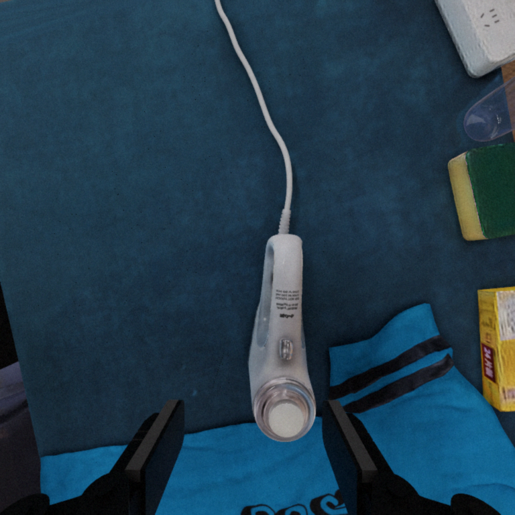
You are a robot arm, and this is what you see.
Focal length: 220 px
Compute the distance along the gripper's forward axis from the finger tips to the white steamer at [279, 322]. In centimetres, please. 10.1 centimetres
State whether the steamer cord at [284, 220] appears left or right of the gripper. Right
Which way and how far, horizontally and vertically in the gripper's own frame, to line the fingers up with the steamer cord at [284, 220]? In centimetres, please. Right by 3.2 centimetres, then up by 11.6 centimetres
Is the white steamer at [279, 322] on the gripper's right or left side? Right
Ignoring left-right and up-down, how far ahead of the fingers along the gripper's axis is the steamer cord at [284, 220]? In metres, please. 0.144 metres
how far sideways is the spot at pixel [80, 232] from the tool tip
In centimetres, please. Left by 23.1 centimetres
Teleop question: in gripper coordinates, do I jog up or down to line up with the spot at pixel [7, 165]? Up
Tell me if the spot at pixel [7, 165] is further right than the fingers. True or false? False
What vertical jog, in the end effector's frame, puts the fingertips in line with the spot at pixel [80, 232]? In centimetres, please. Up by 10.7 centimetres
